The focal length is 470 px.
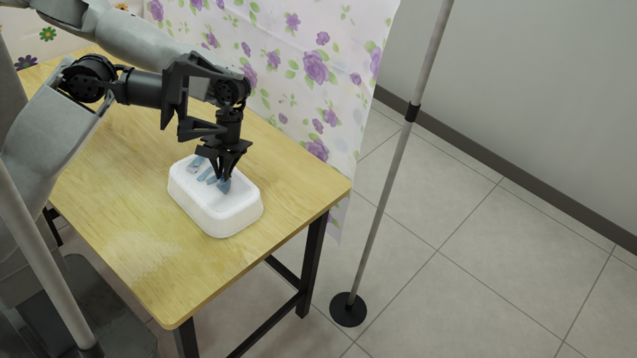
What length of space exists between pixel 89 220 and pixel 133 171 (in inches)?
7.10

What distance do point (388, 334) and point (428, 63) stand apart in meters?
1.158

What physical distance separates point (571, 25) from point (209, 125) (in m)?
1.757

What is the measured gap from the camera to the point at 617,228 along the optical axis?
2.233 m

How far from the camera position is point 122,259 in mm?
1070

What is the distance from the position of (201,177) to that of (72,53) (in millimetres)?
792

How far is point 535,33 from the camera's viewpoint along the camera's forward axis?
6.743ft

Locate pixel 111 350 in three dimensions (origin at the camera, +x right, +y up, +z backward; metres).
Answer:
(-0.620, -0.515, -1.418)

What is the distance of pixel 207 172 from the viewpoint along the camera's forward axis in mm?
1184

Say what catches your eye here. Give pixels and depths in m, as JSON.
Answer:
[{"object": "white storage bin", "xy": [216, 214], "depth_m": 1.103}]

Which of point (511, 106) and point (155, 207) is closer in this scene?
point (155, 207)

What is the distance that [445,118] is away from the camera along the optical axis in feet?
8.539

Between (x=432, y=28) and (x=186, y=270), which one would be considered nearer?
(x=186, y=270)

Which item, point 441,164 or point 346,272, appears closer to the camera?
point 346,272

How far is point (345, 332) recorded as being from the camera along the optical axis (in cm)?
181.1

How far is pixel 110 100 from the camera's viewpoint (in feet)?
2.460

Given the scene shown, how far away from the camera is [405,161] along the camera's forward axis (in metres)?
2.511

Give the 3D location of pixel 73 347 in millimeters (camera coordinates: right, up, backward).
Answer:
(-732, -505, -1415)
